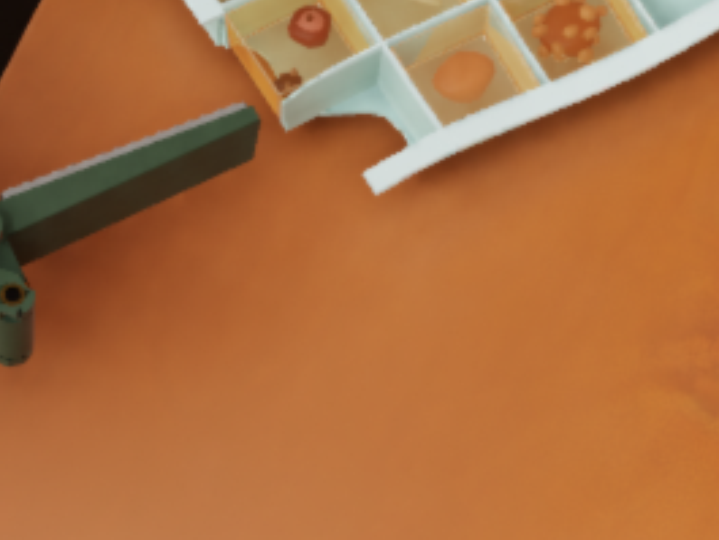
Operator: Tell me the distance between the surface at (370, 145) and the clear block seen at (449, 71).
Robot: around 33 mm
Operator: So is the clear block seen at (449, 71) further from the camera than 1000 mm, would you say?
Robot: no
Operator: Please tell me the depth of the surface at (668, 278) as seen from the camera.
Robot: around 722 mm
